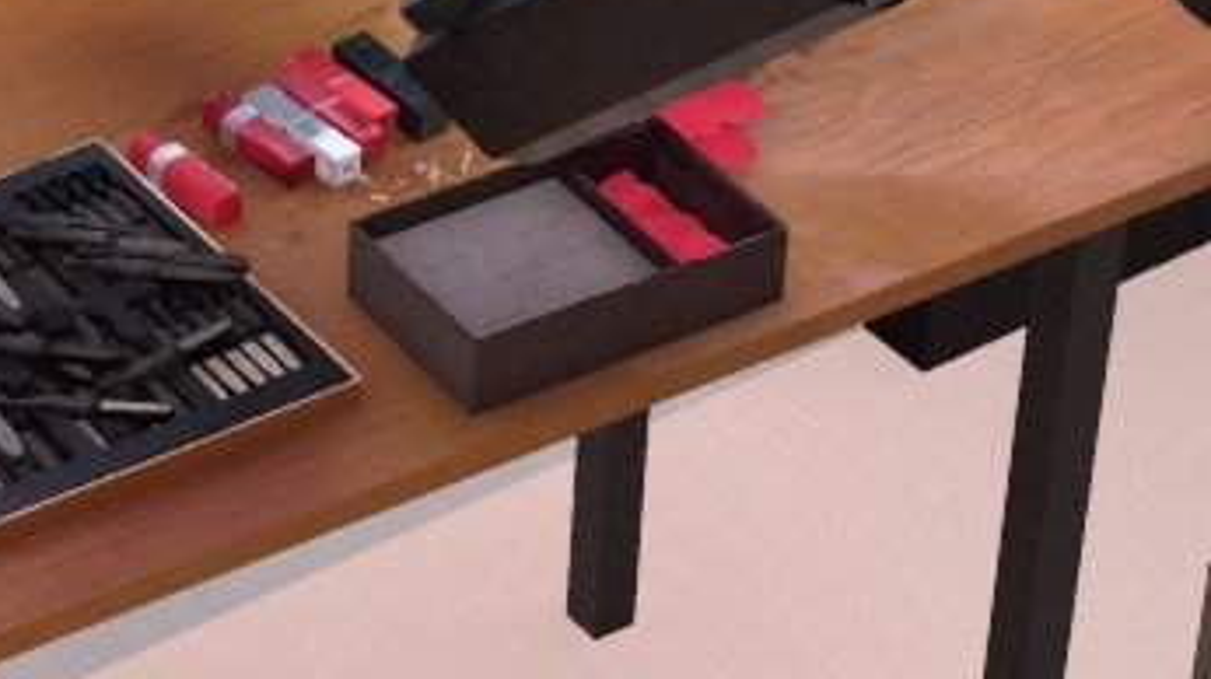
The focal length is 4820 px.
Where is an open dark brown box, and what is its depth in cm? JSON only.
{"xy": [456, 355], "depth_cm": 241.2}
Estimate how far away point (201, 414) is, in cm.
238.7
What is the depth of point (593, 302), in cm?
242.4
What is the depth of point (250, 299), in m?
2.472
